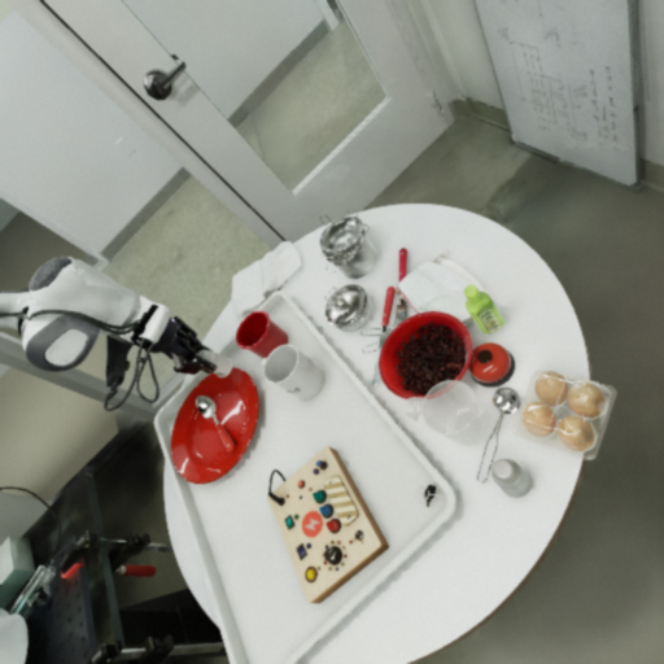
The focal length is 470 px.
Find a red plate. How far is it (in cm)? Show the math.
Location: (231, 394)
Endpoints: (187, 480), (242, 371)
Apparent size = √((242 − 187)² + (480 − 371)²) = 122 px
True size ≈ 25.5 cm
Depth = focal length × true size ÷ apparent size = 470 × 25.5 ÷ 122 = 98.2 cm
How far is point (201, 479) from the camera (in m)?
0.962
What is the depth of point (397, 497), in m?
0.741
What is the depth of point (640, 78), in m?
1.264
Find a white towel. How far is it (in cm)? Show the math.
Location: (282, 260)
Endpoints: (232, 301), (299, 254)
Apparent size = √((299 − 232)² + (301 − 254)²) = 82 px
True size ≈ 21.1 cm
Depth = focal length × true size ÷ apparent size = 470 × 21.1 ÷ 82 = 120.9 cm
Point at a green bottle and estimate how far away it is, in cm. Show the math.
Location: (485, 319)
Endpoints: (471, 315), (492, 301)
Apparent size = √((492 − 471)² + (315 − 301)²) = 25 px
True size ≈ 3.9 cm
Depth = focal length × true size ÷ apparent size = 470 × 3.9 ÷ 25 = 73.3 cm
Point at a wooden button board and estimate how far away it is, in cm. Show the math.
Location: (333, 529)
Endpoints: (293, 473), (351, 578)
Apparent size = √((351 − 293)² + (578 − 473)²) = 120 px
True size ≈ 19.7 cm
Depth = focal length × true size ÷ apparent size = 470 × 19.7 ÷ 120 = 77.2 cm
